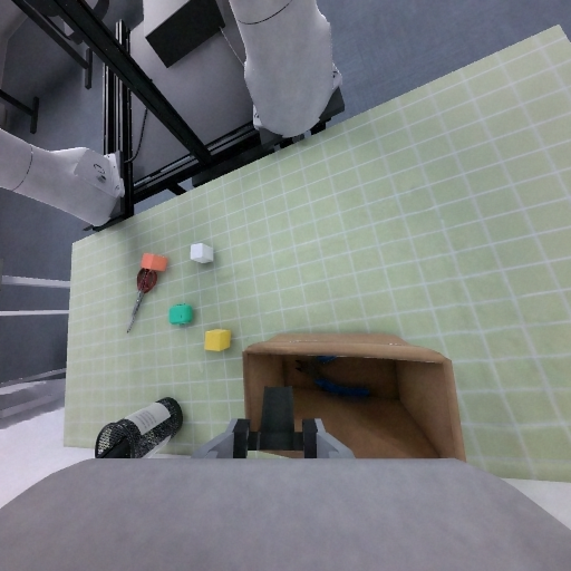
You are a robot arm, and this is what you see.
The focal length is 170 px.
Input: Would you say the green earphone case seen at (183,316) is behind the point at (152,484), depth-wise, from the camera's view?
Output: Yes.
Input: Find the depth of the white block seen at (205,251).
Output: About 36.5 cm.
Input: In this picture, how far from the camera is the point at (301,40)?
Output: About 23.6 cm.
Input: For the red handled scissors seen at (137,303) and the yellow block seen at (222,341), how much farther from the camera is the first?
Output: About 10.8 cm.
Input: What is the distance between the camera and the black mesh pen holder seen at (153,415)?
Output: About 32.0 cm.
